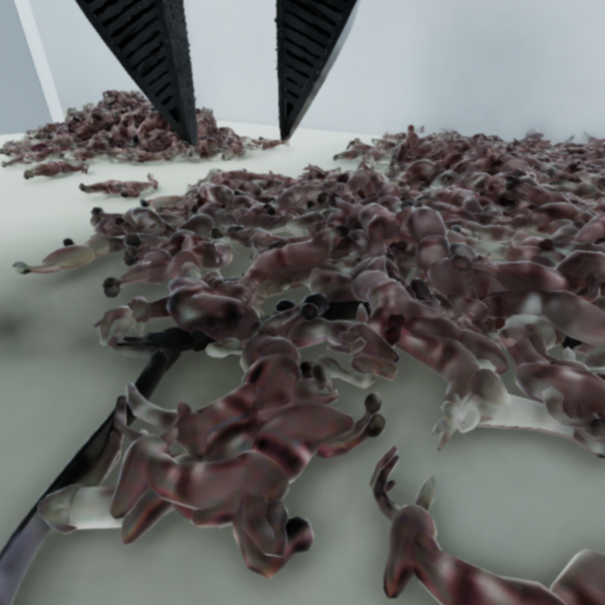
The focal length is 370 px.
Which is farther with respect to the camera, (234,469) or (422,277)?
(422,277)

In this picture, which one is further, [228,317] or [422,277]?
[422,277]

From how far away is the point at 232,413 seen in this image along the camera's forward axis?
7.5cm

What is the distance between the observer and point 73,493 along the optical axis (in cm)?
6.5

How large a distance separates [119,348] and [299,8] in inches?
4.36

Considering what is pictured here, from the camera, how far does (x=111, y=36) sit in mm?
110

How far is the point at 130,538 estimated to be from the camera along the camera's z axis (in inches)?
2.40

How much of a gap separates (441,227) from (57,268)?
6.00 inches

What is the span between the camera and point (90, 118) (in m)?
0.422

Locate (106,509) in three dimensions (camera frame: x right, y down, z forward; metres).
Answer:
(-0.033, 0.035, 0.063)

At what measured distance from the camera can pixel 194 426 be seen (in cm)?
7.1

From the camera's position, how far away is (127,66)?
113 mm

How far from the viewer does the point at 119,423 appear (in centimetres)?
7.7

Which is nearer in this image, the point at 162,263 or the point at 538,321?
the point at 538,321

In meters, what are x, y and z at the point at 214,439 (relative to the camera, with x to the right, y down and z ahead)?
(-0.017, 0.027, 0.073)

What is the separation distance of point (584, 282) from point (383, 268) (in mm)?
55

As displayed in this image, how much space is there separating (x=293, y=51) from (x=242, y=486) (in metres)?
0.117

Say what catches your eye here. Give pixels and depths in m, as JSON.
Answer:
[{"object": "animal figurine", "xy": [266, 377], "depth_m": 0.080}]
